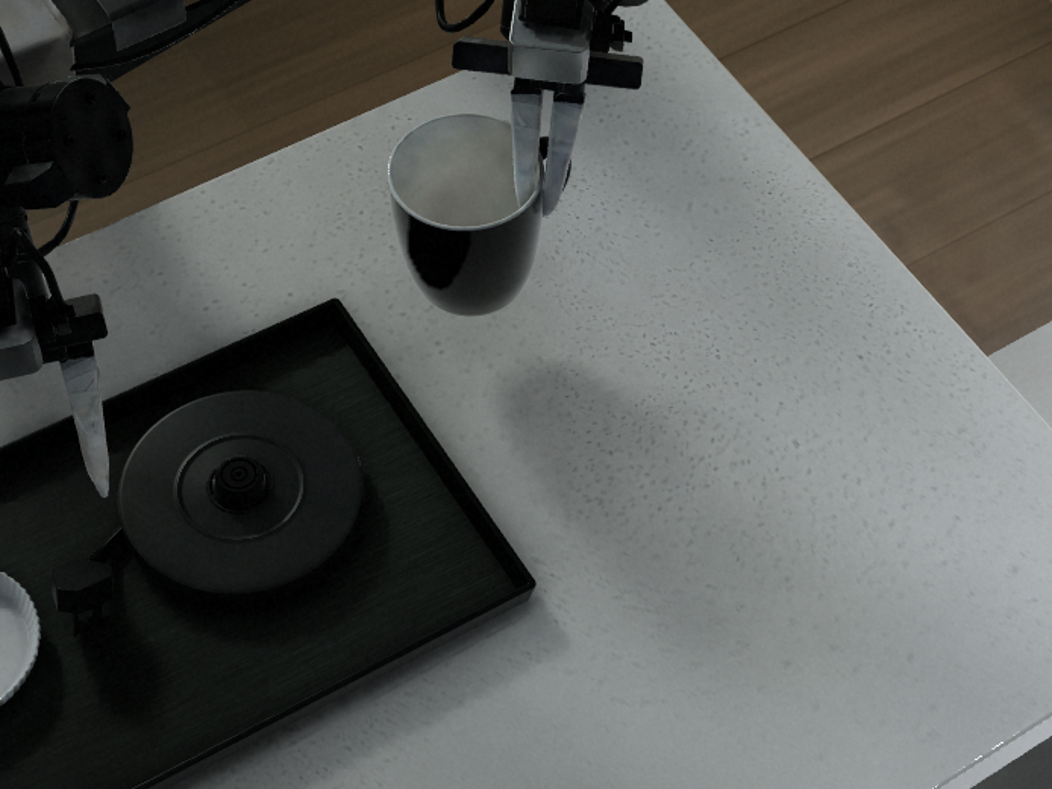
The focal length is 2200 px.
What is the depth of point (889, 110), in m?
2.684
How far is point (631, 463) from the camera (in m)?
1.342
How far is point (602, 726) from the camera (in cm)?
124.2
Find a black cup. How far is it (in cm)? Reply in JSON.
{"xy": [447, 228], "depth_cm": 124.8}
